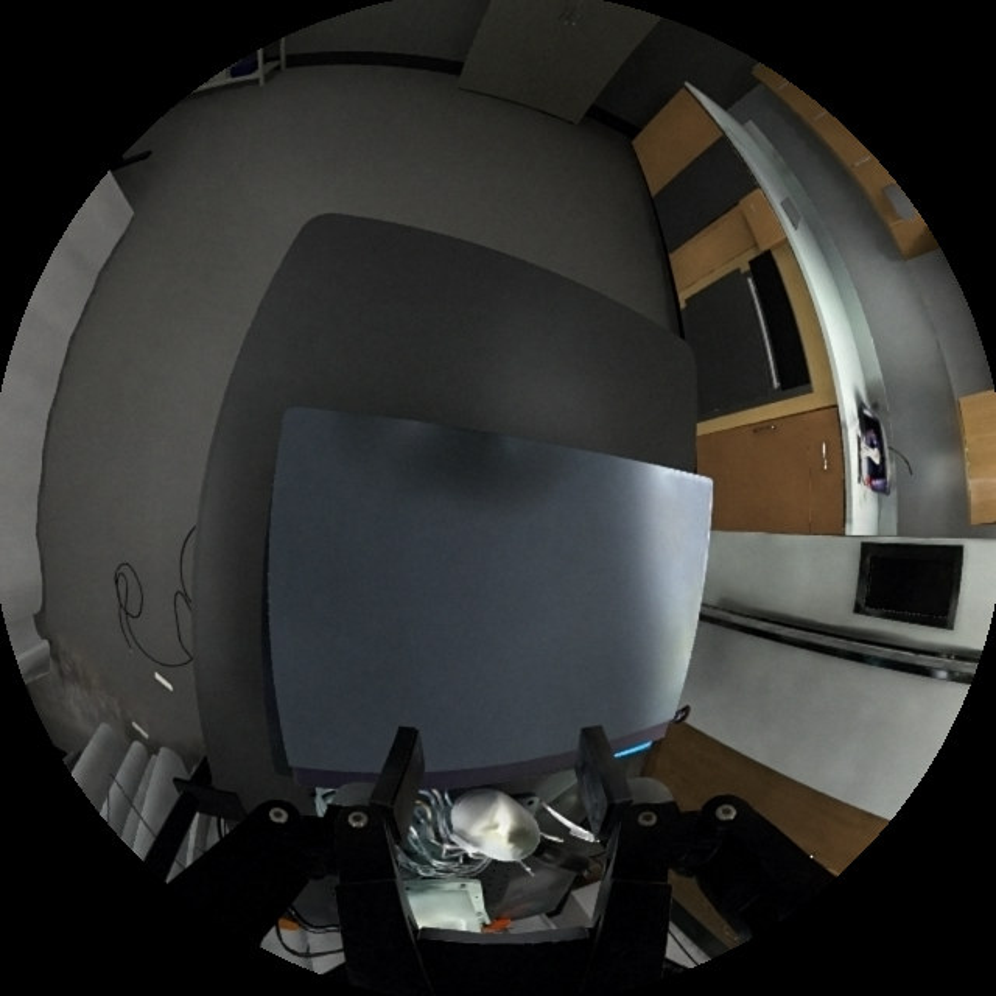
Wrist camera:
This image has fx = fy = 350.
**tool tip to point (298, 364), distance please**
355 mm

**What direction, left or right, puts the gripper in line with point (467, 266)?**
Left

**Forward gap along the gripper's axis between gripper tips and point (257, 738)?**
153 mm

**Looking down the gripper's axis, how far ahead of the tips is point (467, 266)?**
269 mm

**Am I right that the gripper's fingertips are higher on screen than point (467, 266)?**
No

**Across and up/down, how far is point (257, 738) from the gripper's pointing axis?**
Left 270 mm / down 191 mm

